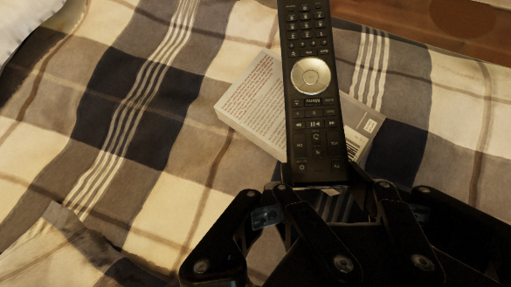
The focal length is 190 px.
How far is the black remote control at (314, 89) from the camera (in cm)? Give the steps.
Physical size ≈ 4.7 cm
Opposite edges: (283, 93), (338, 87)
Apparent size = sqrt((338 - 283)^2 + (93 - 87)^2) = 55 px
Depth = focal length * physical size / apparent size = 190 * 4.7 / 55 = 16.2 cm
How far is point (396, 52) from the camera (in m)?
0.282
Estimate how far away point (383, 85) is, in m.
0.261
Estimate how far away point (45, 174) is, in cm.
26.9
